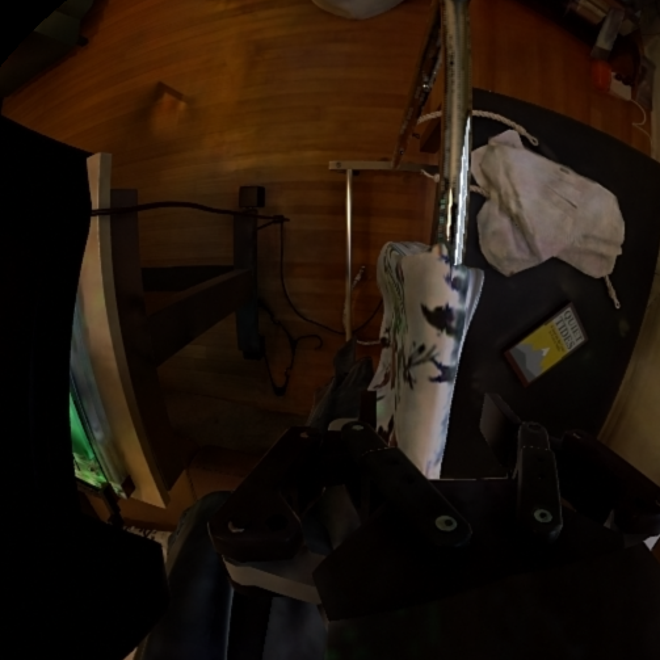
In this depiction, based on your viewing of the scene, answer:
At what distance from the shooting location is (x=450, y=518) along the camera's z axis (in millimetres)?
60

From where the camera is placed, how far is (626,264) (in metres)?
0.49

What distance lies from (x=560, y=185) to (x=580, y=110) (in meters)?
0.75

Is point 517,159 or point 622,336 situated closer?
point 517,159

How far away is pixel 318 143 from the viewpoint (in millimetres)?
928

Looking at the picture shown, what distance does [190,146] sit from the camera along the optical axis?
975 millimetres

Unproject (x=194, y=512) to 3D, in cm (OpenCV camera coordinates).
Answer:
(-10.1, 12.7, 19.4)

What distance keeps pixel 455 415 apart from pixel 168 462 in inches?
24.14

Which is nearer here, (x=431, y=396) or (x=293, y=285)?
(x=431, y=396)

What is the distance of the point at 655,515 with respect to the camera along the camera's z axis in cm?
4.7

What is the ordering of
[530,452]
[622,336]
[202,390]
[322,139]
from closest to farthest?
[530,452]
[622,336]
[322,139]
[202,390]

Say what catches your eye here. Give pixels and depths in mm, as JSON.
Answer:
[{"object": "clothes rack", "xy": [449, 13], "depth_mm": 119}, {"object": "white cloth", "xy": [511, 227], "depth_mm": 464}, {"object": "book", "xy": [553, 335], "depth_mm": 549}, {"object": "floral cloth", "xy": [417, 322], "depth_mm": 187}]

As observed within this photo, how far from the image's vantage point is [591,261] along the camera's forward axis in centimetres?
48.1

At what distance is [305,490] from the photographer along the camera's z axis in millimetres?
110

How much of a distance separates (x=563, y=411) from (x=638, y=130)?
116.3 centimetres

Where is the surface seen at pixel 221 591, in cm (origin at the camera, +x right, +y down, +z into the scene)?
(-6.2, 13.3, 12.5)

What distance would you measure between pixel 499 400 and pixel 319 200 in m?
0.97

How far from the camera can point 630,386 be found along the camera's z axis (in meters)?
0.86
